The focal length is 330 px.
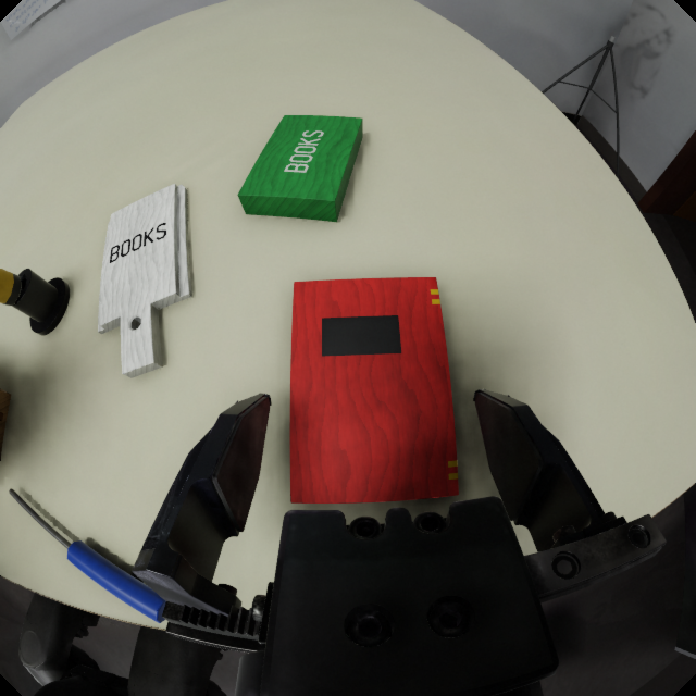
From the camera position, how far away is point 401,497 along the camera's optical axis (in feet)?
0.381

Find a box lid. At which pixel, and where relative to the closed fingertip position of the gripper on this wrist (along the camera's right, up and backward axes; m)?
(293, 156), offset (-0.042, 0.139, -0.051)

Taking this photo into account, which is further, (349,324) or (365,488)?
(349,324)

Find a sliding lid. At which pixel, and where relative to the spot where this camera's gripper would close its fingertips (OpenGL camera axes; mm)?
[134, 272], offset (-135, 67, -39)

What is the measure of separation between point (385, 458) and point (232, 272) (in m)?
0.125

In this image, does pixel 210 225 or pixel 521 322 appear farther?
pixel 210 225

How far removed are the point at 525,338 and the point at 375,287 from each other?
83 millimetres

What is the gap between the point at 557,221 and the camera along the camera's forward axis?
17.8 cm

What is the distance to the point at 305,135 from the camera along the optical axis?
183 millimetres

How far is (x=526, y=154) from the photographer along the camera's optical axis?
0.201 meters

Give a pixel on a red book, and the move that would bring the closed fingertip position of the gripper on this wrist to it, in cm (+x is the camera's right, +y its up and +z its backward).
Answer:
[343, 424], offset (-1.0, -0.8, -0.2)

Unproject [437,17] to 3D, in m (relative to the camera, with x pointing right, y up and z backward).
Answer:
(0.152, 0.559, -0.340)

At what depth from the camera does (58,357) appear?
15.8 centimetres

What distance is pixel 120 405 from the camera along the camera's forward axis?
147 mm

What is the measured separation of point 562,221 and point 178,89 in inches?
16.28

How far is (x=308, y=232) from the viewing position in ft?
0.580

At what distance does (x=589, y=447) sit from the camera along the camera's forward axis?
0.132m

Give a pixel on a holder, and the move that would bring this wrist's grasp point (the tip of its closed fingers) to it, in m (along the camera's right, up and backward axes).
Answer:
(47, 308), offset (-0.214, 0.049, -0.033)

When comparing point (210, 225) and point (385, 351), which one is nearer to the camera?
point (385, 351)

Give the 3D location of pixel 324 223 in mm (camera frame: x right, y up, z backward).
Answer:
(-13, 71, -178)

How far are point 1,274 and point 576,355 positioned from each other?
1.117 feet
